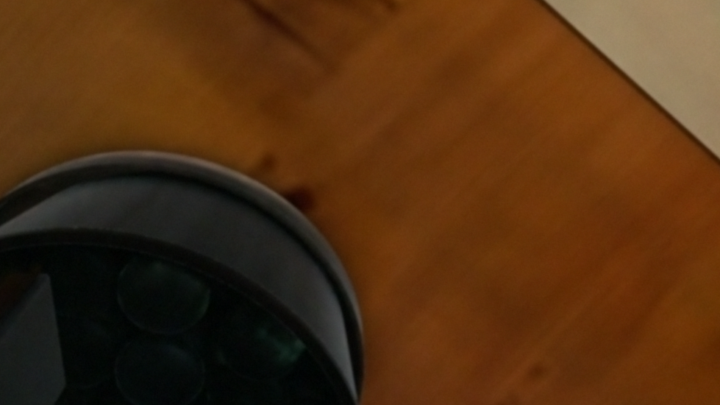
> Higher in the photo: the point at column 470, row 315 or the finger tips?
The finger tips
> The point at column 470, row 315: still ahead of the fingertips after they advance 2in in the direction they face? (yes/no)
Yes
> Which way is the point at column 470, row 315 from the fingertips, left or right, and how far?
1.6cm to the right
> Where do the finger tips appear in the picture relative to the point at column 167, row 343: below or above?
Above
